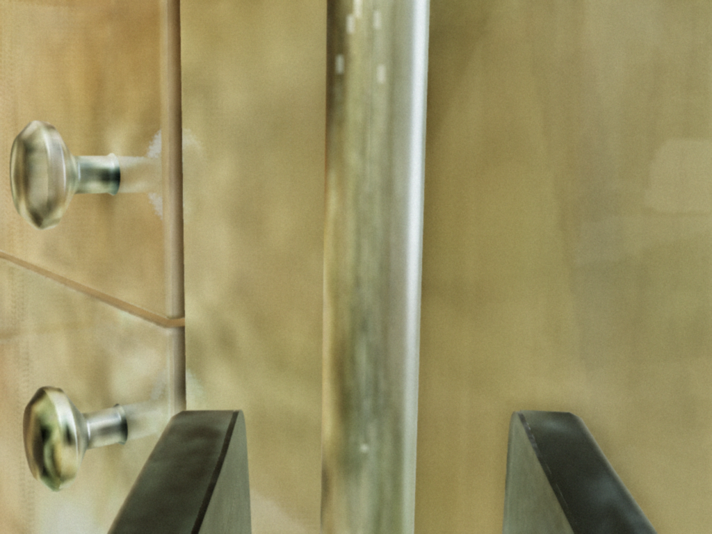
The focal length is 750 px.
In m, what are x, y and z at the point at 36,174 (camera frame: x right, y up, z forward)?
(-0.084, 0.025, 0.200)

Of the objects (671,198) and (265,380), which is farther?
(265,380)

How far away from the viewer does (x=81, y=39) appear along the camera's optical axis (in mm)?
237

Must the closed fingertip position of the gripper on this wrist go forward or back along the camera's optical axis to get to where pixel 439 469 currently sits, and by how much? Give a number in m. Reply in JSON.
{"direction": "forward", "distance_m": 0.042}

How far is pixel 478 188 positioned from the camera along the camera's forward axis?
0.111 meters

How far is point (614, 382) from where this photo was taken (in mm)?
95

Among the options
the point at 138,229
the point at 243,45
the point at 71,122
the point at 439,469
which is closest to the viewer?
the point at 439,469

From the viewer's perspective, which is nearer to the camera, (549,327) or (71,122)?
(549,327)

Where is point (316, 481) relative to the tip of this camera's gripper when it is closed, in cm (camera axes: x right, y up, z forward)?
(-1.0, -1.9, 7.0)

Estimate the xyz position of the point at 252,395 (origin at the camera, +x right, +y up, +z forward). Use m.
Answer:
(-0.023, -0.029, 0.168)

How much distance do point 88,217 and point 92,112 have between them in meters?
0.034

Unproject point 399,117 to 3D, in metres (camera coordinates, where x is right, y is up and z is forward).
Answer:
(0.005, 0.017, 0.084)

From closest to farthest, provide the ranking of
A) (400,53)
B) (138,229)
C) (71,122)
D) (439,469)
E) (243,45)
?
(400,53), (439,469), (243,45), (138,229), (71,122)

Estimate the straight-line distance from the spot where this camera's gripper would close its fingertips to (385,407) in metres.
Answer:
0.011

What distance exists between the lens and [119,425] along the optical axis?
0.230m

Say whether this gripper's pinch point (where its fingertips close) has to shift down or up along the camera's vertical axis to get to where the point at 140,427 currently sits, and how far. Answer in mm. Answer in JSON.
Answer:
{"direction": "down", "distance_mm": 23}

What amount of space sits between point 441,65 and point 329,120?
35mm

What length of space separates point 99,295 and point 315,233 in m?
0.130

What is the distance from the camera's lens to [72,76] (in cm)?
24.6

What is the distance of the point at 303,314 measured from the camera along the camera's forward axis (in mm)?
149

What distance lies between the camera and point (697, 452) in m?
0.087

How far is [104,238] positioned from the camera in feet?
0.767

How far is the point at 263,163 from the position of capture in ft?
0.515

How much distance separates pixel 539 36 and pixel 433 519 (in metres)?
0.077

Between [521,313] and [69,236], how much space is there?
0.647 ft

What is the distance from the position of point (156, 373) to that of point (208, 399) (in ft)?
0.102

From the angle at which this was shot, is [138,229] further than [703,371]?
Yes
